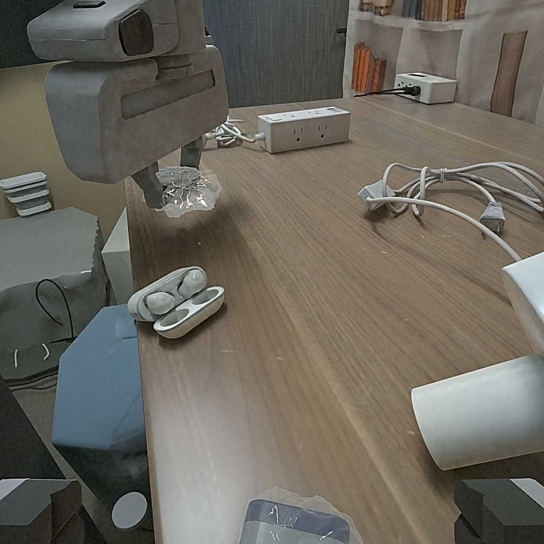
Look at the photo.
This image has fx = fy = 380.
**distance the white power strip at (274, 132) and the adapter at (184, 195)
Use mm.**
Around 305 millimeters

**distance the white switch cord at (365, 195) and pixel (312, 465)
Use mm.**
Around 284 millimeters

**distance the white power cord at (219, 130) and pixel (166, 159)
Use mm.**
Around 131 millimeters

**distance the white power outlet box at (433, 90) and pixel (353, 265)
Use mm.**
Around 704 millimeters

